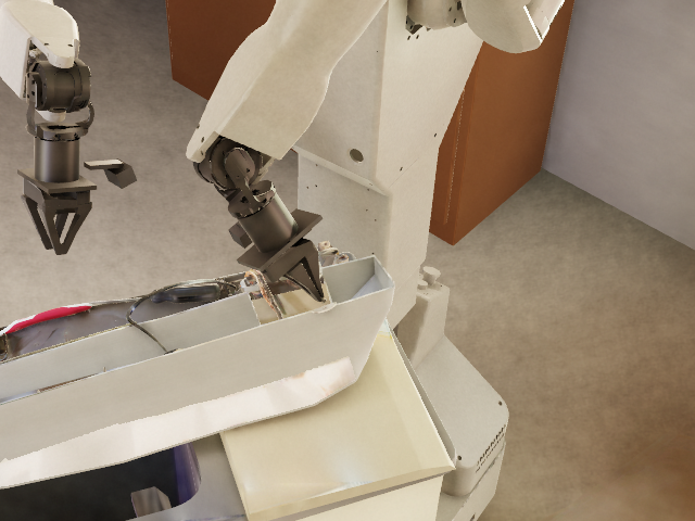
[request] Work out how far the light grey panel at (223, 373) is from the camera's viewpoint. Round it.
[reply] 1.5 meters
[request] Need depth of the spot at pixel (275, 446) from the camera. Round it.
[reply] 1.5 meters
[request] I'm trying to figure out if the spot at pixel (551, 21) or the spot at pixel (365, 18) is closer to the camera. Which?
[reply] the spot at pixel (365, 18)
